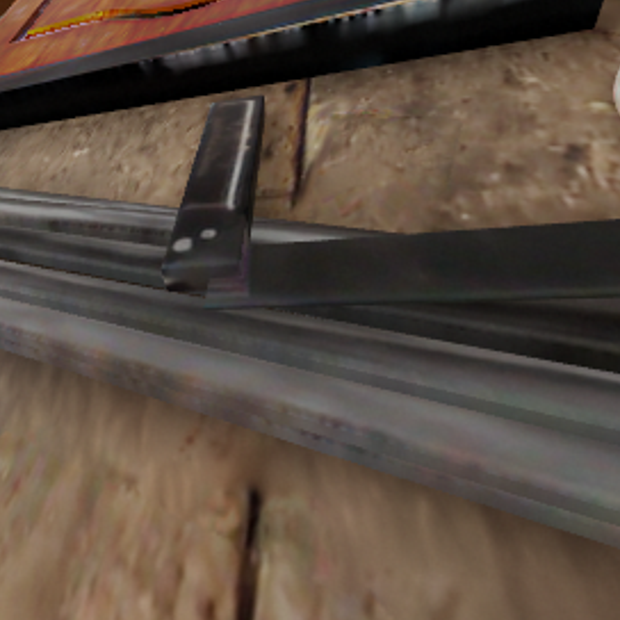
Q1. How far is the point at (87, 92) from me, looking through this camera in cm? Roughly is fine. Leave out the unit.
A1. 30

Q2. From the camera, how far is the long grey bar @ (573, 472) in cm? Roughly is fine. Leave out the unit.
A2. 15

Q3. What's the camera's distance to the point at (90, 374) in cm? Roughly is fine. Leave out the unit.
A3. 19

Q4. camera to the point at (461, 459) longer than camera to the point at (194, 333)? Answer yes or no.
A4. No

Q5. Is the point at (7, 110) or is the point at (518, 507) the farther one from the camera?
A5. point at (7, 110)

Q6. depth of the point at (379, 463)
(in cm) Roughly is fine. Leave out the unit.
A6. 16

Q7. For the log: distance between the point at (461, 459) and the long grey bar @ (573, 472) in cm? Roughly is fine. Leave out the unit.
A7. 2

